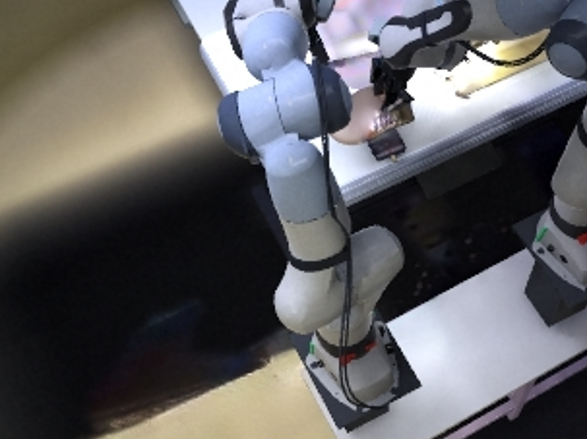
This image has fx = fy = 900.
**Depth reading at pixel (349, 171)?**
approx. 2.11 m

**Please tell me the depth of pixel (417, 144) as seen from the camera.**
approx. 2.13 m

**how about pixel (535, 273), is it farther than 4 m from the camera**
no

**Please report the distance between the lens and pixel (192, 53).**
approx. 3.26 m

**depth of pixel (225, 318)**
approx. 2.76 m

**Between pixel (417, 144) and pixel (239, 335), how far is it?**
approx. 0.92 m

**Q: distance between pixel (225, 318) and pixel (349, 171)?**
approx. 0.84 m

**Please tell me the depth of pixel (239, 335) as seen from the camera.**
approx. 2.73 m

